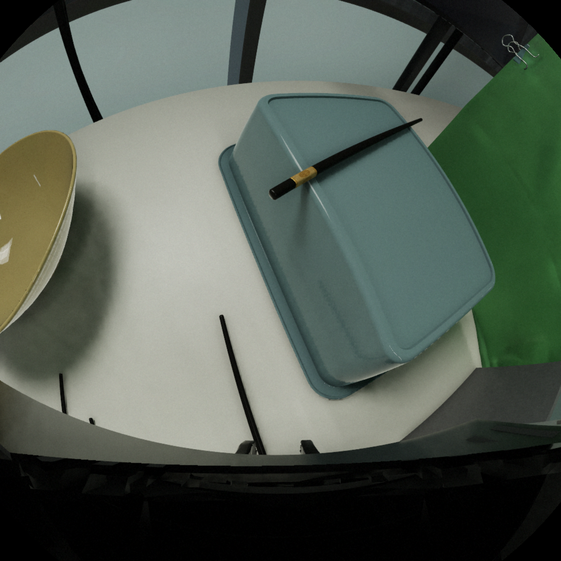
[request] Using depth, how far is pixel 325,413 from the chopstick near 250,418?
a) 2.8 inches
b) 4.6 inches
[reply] a
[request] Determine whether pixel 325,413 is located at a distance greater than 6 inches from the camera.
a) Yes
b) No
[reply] a
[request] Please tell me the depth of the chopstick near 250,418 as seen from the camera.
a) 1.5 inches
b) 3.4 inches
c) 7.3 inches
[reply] c
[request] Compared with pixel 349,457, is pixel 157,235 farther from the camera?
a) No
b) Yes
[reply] b
